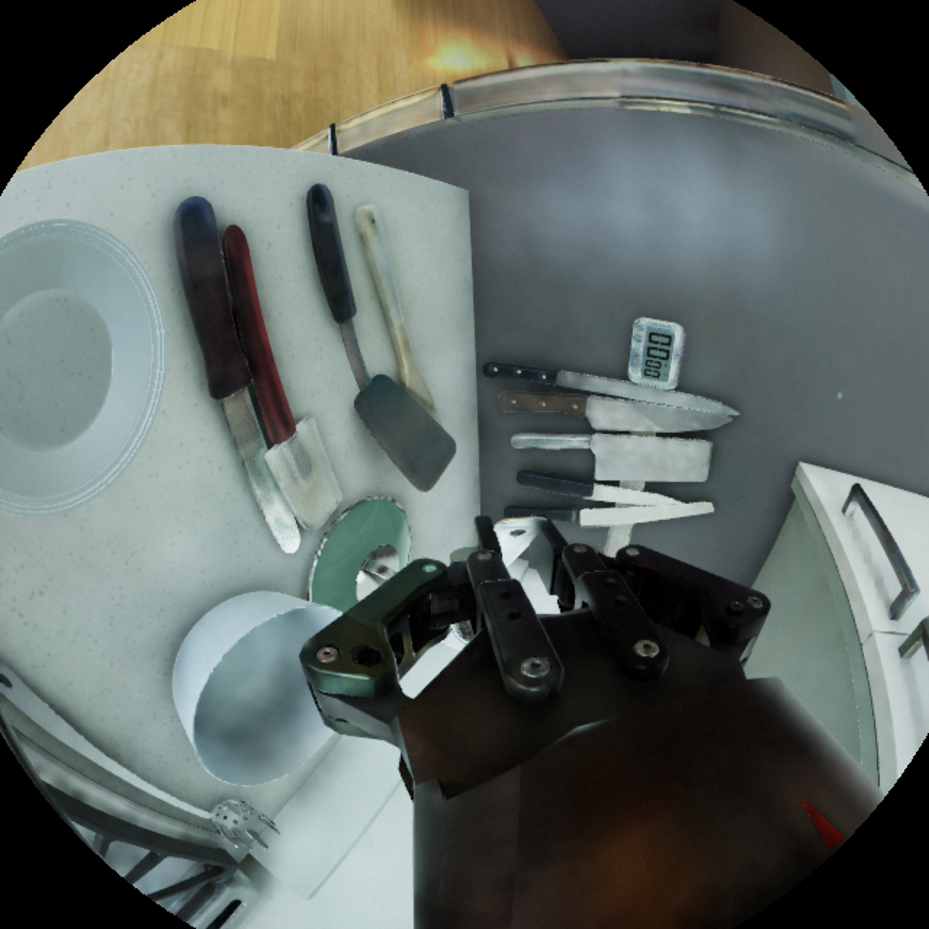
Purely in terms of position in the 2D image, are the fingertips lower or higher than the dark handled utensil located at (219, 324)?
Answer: The fingertips are lower in the 2D image.
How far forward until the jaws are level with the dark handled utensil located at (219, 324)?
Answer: 5.2 cm in the pointing direction.
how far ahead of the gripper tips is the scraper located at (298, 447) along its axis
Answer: It's 11.7 cm.
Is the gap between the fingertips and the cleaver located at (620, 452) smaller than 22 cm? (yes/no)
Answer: no
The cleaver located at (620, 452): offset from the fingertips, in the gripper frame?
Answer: You'd move 21.8 cm to the right, 2.8 cm down and 30.6 cm forward.
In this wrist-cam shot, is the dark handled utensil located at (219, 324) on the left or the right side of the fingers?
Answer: Left, as far as I can tell.
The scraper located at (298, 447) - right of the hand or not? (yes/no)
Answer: no
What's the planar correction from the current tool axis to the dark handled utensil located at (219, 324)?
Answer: The in-plane displacement from the gripper axis to the dark handled utensil located at (219, 324) amounts to 16.8 cm to the left and 11.2 cm up.
